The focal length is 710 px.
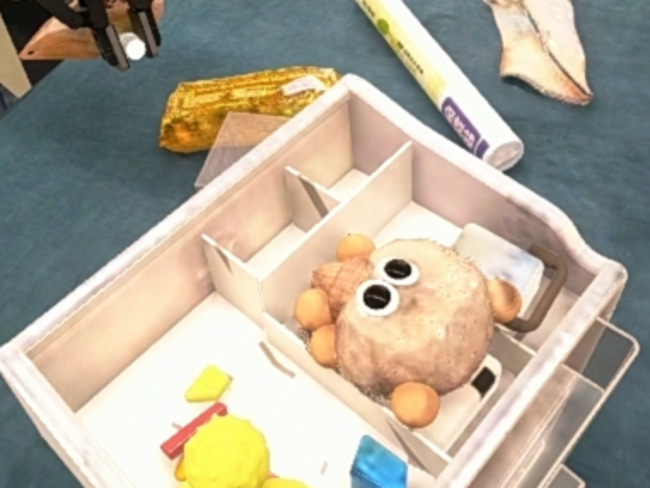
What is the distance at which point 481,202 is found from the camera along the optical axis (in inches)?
13.47

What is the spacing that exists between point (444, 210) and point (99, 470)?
0.674 feet

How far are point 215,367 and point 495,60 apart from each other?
0.550 m

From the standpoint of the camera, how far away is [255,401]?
1.020 feet

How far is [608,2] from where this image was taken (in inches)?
31.79

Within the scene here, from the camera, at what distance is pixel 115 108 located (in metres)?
0.730

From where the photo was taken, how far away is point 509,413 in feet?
0.911

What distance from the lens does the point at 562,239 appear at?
323 millimetres

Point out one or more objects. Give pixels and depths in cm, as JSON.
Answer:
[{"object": "plush keychain", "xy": [425, 313], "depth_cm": 27.1}]

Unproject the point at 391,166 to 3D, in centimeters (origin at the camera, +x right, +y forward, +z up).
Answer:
(3.1, 34.2, 3.7)

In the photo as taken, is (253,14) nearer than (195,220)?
No

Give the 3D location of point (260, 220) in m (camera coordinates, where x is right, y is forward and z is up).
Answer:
(-0.032, 0.350, 0.011)

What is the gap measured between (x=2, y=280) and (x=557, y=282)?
0.466 metres

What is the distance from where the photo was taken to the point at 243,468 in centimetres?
24.4

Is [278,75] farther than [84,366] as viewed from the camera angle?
Yes

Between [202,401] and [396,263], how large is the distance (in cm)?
10.4

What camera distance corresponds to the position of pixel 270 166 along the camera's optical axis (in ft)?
1.097

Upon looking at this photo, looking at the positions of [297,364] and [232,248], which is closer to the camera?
[297,364]
